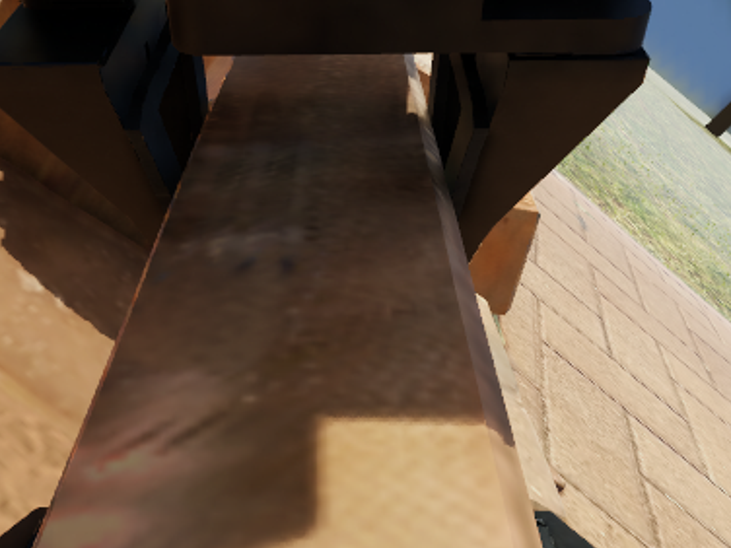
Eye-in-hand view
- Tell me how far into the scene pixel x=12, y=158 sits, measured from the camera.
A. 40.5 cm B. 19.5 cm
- A.
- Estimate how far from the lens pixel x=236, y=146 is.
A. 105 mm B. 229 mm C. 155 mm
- C.
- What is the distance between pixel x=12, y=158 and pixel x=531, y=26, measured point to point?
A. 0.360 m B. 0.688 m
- A.
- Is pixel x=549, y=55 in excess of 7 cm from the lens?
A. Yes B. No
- A.
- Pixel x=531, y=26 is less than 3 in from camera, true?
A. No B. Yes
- A.
